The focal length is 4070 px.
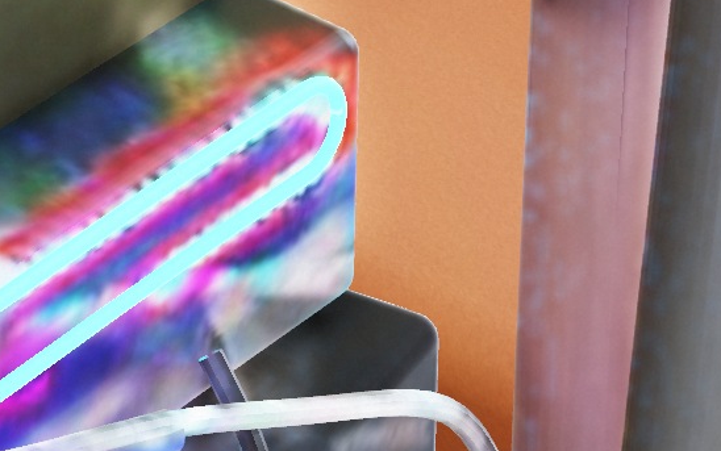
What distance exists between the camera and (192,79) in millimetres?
819

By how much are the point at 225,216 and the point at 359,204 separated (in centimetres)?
87.4

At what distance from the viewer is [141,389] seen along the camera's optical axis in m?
0.819

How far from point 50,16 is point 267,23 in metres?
0.053

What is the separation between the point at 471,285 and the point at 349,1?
8.32 inches

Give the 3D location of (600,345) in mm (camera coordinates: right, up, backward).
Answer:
(51, -25, -866)

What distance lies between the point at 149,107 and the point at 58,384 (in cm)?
5.9

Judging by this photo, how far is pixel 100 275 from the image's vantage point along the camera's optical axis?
79.2cm

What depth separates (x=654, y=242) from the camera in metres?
0.812

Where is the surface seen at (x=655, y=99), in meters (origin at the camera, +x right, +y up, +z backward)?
(0.061, 0.026, -0.835)

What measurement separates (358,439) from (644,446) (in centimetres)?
6.0

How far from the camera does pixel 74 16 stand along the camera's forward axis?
0.810 metres

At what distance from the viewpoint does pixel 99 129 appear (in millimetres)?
804

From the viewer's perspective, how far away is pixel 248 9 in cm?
84.0

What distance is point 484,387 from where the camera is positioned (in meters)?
1.619

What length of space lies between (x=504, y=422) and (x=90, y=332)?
2.732ft

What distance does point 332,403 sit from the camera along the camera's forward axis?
770 mm

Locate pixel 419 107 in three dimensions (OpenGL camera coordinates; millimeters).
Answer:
(25, 51, -1744)
